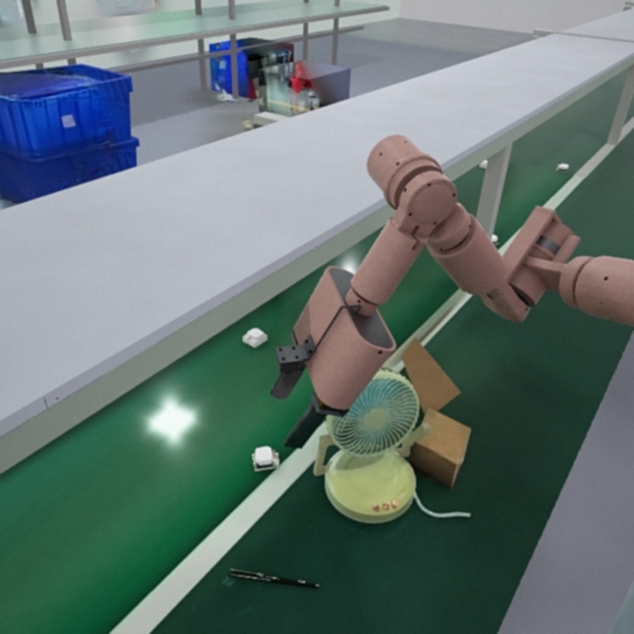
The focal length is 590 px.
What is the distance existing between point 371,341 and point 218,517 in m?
0.479

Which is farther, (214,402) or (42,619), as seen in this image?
(214,402)

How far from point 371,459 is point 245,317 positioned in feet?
1.794

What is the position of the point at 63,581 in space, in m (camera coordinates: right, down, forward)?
(-0.357, 0.374, 0.832)

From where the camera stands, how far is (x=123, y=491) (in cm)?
96.6

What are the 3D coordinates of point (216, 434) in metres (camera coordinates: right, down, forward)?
(-0.185, 0.216, 1.082)

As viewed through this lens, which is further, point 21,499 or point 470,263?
point 21,499

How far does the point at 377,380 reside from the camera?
0.868 metres

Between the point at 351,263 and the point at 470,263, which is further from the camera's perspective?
the point at 351,263

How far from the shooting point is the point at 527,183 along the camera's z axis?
2.230m

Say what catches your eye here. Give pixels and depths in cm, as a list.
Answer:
- circuit board (272, 460): 102.4 cm
- black tweezers (281, 581): 83.8 cm
- brown cardboard box (446, 433): 99.6 cm
- pale green desk fan (385, 497): 92.2 cm

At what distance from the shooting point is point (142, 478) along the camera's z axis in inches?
38.96

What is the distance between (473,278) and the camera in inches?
28.10

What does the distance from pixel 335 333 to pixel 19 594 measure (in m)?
0.588

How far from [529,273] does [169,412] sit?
2.301 feet

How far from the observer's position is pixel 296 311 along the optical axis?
1.435 metres

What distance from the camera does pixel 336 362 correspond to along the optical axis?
63.6 centimetres

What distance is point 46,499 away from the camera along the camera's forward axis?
3.109ft
